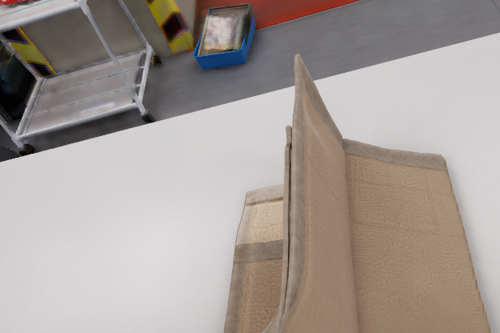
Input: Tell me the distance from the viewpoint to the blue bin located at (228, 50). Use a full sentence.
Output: The distance between the lens and the blue bin located at (228, 50) is 1.9 meters.
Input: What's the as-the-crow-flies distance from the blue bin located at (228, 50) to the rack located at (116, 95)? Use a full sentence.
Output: The distance from the blue bin located at (228, 50) to the rack located at (116, 95) is 0.5 meters.
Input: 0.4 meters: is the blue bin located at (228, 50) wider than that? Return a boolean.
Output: false
